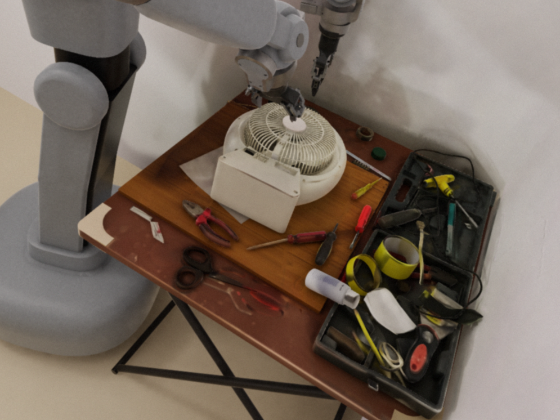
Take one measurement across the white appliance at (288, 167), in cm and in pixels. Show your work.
Physical size ≈ 27.2 cm
Opposite edges: (225, 136), (331, 189)
Size in the image = sqrt((331 - 225)^2 + (189 - 136)^2) = 119 px
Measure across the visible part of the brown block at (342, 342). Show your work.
Physical size ≈ 7.8 cm
Opposite edges: (327, 330), (363, 358)
Size in the image = sqrt((363 - 327)^2 + (358 - 330)^2) = 46 px
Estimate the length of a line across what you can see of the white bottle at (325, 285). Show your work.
Physical size ≈ 8.3 cm
Opposite edges: (306, 275), (344, 295)
Size in the image = sqrt((344 - 306)^2 + (295 - 275)^2) = 43 px
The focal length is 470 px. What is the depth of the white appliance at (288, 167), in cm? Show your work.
Distance from the camera = focal length * physical size / size in the image = 470 * 27.2 / 119 = 107.4 cm
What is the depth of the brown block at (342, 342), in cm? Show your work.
Distance from the camera = focal length * physical size / size in the image = 470 * 7.8 / 46 = 79.7 cm
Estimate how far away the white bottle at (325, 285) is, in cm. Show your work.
Distance from the camera = focal length * physical size / size in the image = 470 * 8.3 / 43 = 90.7 cm
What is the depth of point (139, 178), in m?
1.04
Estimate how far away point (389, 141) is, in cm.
136.0
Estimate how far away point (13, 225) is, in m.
1.42
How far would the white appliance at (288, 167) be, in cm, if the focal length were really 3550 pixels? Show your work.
Distance from the camera = focal length * physical size / size in the image = 3550 * 27.2 / 119 = 811.4 cm
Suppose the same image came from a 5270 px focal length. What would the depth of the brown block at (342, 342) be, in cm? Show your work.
Distance from the camera = focal length * physical size / size in the image = 5270 * 7.8 / 46 = 893.6 cm
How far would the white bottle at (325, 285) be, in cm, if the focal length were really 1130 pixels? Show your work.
Distance from the camera = focal length * physical size / size in the image = 1130 * 8.3 / 43 = 218.1 cm
